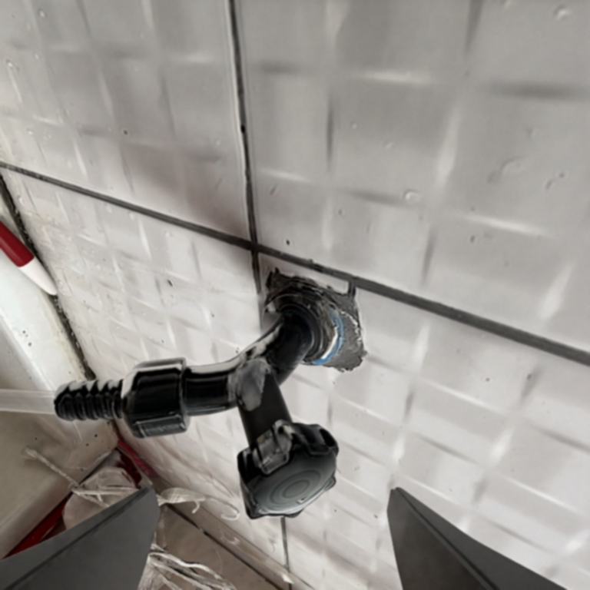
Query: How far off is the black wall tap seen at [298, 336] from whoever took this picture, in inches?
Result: Roughly 6.5 in.
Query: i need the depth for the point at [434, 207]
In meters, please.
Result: About 0.128 m.
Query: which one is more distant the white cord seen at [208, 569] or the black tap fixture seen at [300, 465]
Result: The white cord sits farther back.
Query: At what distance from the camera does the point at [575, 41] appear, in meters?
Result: 0.091 m, roughly.
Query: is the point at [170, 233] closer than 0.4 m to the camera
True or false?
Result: True
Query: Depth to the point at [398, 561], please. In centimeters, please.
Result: It's roughly 10.6 cm from the lens.
